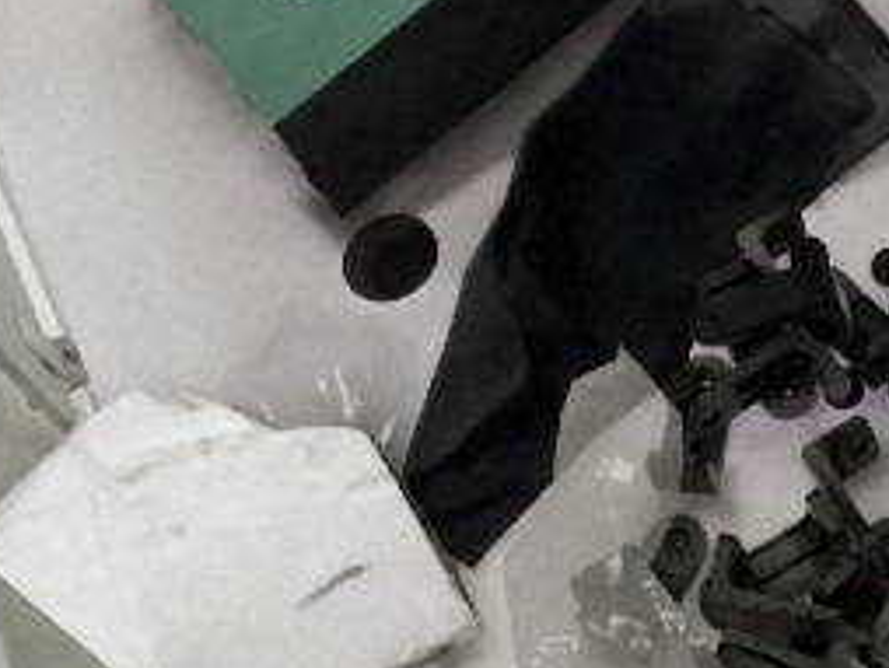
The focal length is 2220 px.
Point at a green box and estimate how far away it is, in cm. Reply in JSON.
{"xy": [421, 64], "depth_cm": 133.8}
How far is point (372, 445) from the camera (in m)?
1.272
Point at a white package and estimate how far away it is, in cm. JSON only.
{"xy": [229, 515], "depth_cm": 124.0}
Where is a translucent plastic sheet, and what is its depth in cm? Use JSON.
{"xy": [596, 606], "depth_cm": 115.8}
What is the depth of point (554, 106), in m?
1.385
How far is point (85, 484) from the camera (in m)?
1.276
